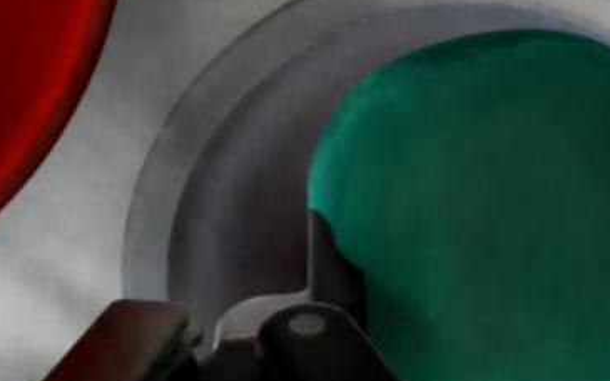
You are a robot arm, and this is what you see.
Question: For this image, determine the depth of the green plushie seen at 500,211. [inches] Round it.
Answer: 5

Question: distance from camera to the point at 111,174? [inches] Round it.
Answer: 10

Question: Camera distance of the point at 318,331? [inches] Round it.
Answer: 5

